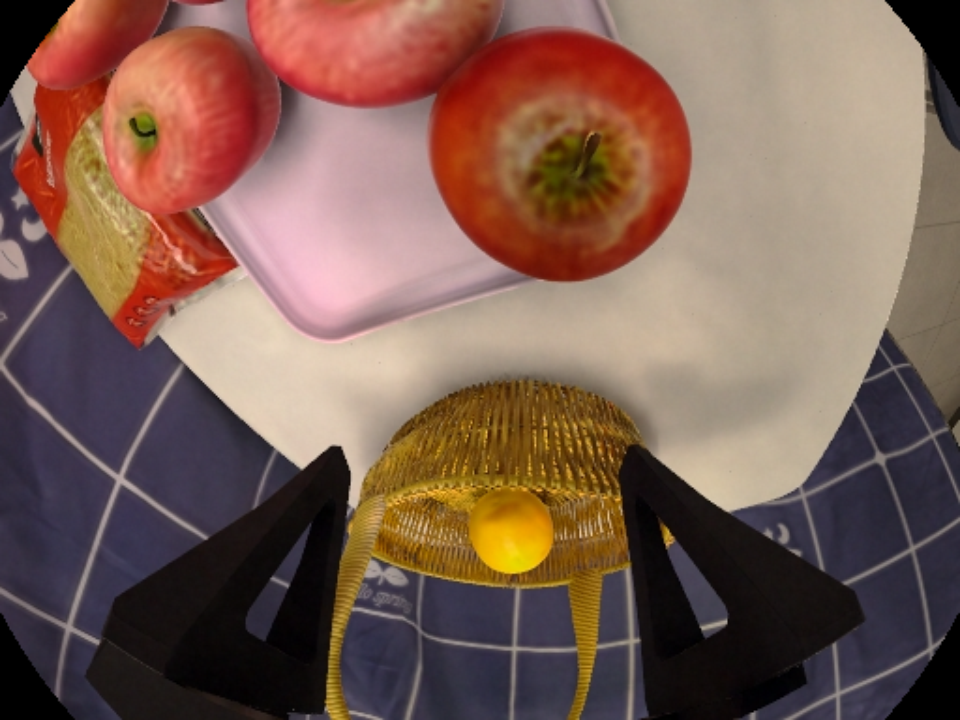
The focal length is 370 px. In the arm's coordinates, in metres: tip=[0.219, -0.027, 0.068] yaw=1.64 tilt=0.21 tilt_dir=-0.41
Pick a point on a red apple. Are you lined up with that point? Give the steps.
Red apple: at (606, 130)
Going straight down, the gripper lands at: (504, 269)
Error right in the image: about 0.026 m
Error up in the image: about 0.081 m
Image right, in the arm's axes = (cos(yaw), sin(yaw)) = (cos(1.64), sin(1.64)) = (-0.069, 0.998)
Image up, in the arm's axes = (-sin(yaw), cos(yaw)) = (-0.998, -0.069)
Move = error right * image right + error up * image up = 0.026 * (-0.069, 0.998) + 0.081 * (-0.998, -0.069) = (-0.083, 0.020) m
Target = tip + move = (0.219, -0.027) + (-0.083, 0.020) = (0.136, -0.007) m
Distance to move = sqrt((-0.083)^2 + 0.020^2) = 0.085 m
Lined up (within 0.02 m)? 0.085 >= 0.02, so no
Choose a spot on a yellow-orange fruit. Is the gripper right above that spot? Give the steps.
Yellow-orange fruit: at (520, 535)
Going straight down, the gripper lands at: (504, 269)
Error right in the image: about 0.028 m
Error up in the image: about -0.214 m
Image right, in the arm's axes = (cos(yaw), sin(yaw)) = (cos(1.64), sin(1.64)) = (-0.069, 0.998)
Image up, in the arm's axes = (-sin(yaw), cos(yaw)) = (-0.998, -0.069)
Move = error right * image right + error up * image up = 0.028 * (-0.069, 0.998) + (-0.214) * (-0.998, -0.069) = (0.212, 0.043) m
Target = tip + move = (0.219, -0.027) + (0.212, 0.043) = (0.431, 0.016) m
Distance to move = sqrt(0.212^2 + 0.043^2) = 0.216 m
Lined up (within 0.02 m)? 0.216 >= 0.02, so no
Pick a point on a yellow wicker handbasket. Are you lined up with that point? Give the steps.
Yellow wicker handbasket: at (473, 462)
Going straight down, the gripper lands at: (504, 269)
Error right in the image: about -0.009 m
Error up in the image: about -0.078 m
Image right, in the arm's axes = (cos(yaw), sin(yaw)) = (cos(1.64), sin(1.64)) = (-0.069, 0.998)
Image up, in the arm's axes = (-sin(yaw), cos(yaw)) = (-0.998, -0.069)
Move = error right * image right + error up * image up = -0.009 * (-0.069, 0.998) + (-0.078) * (-0.998, -0.069) = (0.078, -0.004) m
Target = tip + move = (0.219, -0.027) + (0.078, -0.004) = (0.297, -0.031) m
Distance to move = sqrt(0.078^2 + (-0.004)^2) = 0.078 m
Lined up (within 0.02 m)? 0.078 >= 0.02, so no
